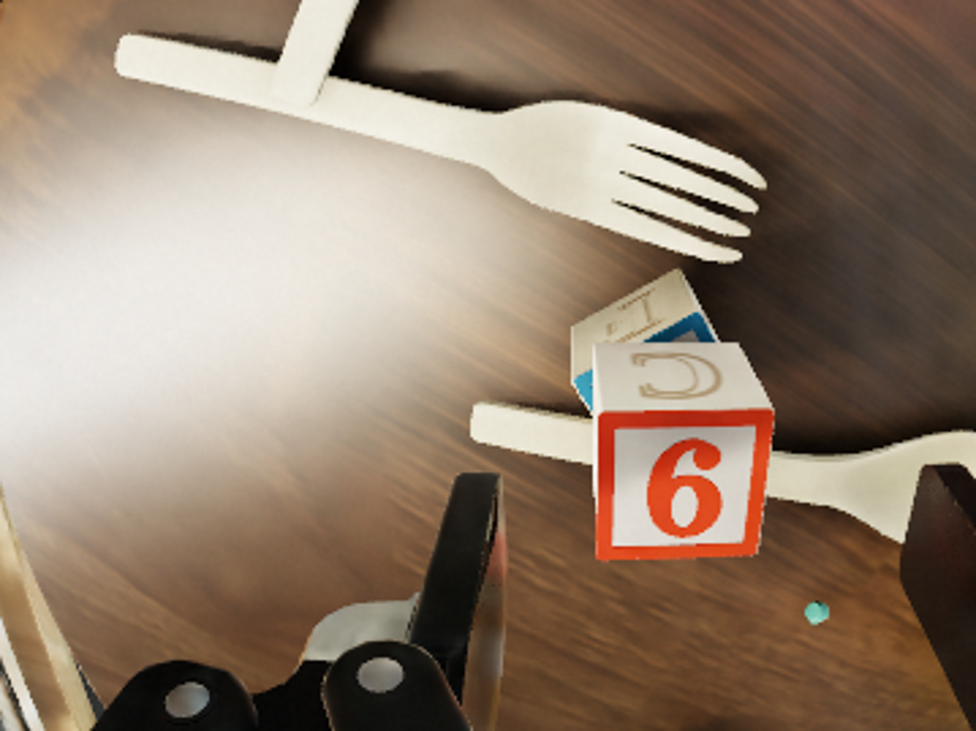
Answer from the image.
gripper-frame vertical shift to the fork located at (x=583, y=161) - Up 4.0 centimeters
lateral move to align with the fork - Left 2.0 centimeters
the block located at (x=656, y=411) up/down offset (gripper frame) - Up 1.0 centimeters
